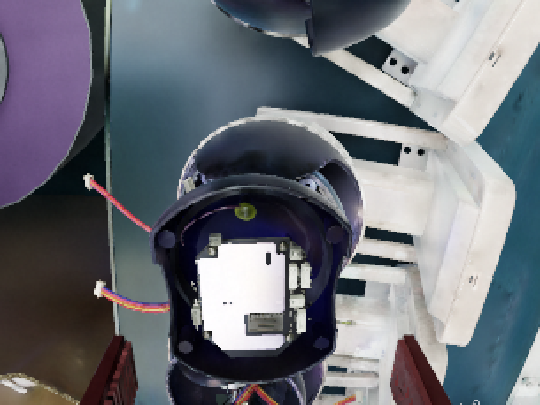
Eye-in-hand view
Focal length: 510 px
- I'd like the distance from the camera to pixel (533, 151). Measure in centimetres. Roughly is fine.
- 41 centimeters
- Compare the dark rounded cover at pixel (254, 312) with pixel (270, 131): which one is closer to the camera?
- the dark rounded cover at pixel (254, 312)
- Is pixel (452, 105) at a shallower depth than pixel (397, 55)?
- yes
- What's the range from the camera to pixel (434, 358)? Measure in centimetres. Roughly is fine.
- 29 centimeters
- In the actual world, the dark rounded cover at pixel (254, 312) is how far from pixel (526, 103)? Measure in centimetres. Roughly is fine.
- 31 centimeters
